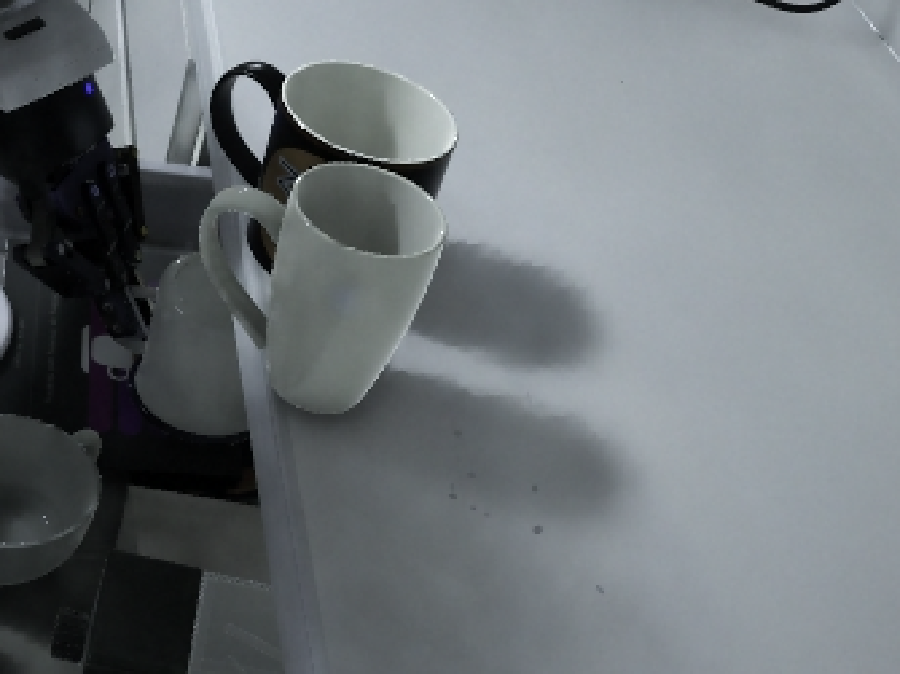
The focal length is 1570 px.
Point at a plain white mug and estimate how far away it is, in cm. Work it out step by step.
Location: (353, 216)
Edge pixels: (201, 218), (410, 322)
Apparent size = √((410 - 201)² + (322 - 218)²) = 233 px
Actual size ≈ 10.3 cm
Depth = focal length · actual size / apparent size = 1570 · 10.3 / 233 = 69.4 cm
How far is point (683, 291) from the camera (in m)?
0.91
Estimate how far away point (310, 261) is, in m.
0.67
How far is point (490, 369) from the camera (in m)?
0.79
